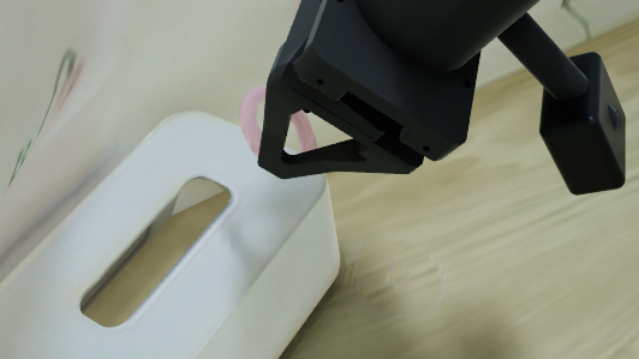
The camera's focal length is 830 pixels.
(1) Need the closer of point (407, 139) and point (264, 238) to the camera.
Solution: Point (407, 139).
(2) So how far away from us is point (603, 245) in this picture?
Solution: 0.51 metres.
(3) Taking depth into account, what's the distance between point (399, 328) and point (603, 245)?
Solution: 0.14 metres.
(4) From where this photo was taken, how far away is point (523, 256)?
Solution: 0.50 metres.
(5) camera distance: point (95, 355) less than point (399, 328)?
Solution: Yes.
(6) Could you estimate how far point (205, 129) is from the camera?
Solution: 0.48 metres.
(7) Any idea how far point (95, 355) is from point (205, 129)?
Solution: 0.15 metres.
